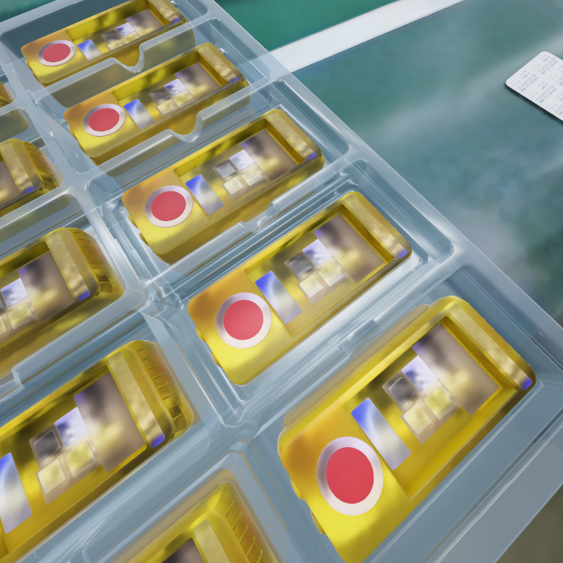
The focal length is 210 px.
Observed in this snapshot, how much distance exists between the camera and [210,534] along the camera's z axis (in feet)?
0.314

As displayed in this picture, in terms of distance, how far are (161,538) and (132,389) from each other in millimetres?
71

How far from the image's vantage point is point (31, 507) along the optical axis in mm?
108

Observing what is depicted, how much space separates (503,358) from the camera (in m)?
0.112

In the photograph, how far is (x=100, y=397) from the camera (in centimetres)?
12.1

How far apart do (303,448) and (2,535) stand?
0.154 metres

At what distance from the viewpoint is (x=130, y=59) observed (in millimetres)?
200

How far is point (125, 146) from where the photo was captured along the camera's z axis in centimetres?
16.6

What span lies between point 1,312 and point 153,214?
0.110 m

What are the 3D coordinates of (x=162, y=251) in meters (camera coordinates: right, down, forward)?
(-0.075, -0.019, 0.138)

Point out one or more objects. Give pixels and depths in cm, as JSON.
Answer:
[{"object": "yellow rectangular gadget", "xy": [46, 457], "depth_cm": 11.4}]

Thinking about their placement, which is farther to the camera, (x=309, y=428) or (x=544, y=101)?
(x=544, y=101)

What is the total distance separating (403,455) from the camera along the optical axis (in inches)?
4.22

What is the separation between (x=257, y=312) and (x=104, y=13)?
315 millimetres

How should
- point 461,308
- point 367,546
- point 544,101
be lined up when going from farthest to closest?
point 544,101, point 461,308, point 367,546

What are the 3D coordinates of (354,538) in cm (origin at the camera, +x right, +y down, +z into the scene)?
(3.4, 11.8, 9.3)

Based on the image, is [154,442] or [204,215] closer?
[154,442]

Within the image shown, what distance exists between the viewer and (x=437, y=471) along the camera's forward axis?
99 millimetres
